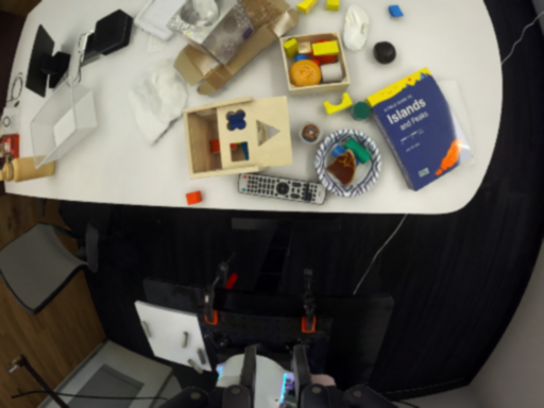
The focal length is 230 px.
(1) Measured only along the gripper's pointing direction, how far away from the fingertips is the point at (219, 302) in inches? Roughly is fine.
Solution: 14 in.
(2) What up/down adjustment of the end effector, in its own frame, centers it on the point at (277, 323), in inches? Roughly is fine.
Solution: 7 in down.
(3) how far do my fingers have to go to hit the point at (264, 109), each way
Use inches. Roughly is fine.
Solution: 1 in left / 10 in up / 11 in forward.
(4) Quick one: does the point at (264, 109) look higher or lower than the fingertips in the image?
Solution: Higher.
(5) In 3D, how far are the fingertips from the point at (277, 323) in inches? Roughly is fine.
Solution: 14 in.
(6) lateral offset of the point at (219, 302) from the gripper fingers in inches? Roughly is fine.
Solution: 5 in left.
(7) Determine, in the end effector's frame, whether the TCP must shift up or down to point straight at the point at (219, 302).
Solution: Down.
